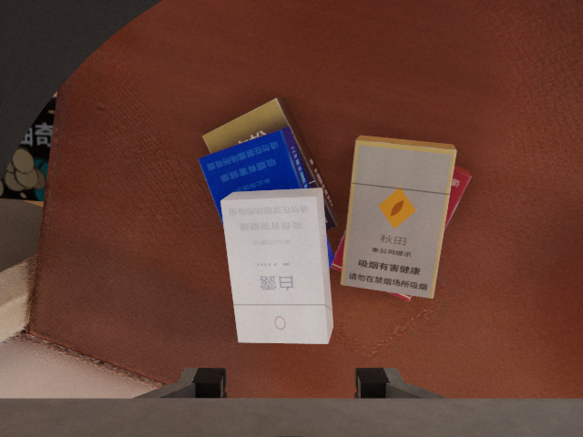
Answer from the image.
[request] Estimate depth: the white cigarette box at (265, 252). (Unit: centimetres)
[reply] 31.0 cm
[request] does the grey cigarette pack at (398, 198) exceed 67 cm in distance from the camera
[reply] no
[request] Depth estimate for the blue cigarette pack at (223, 173), please. (Unit: centimetres)
[reply] 32.7 cm
[request] Say how far the blue cigarette pack at (223, 173) is from the white cigarette box at (265, 252). (Unit: centimetres)
[reply] 5.6 cm
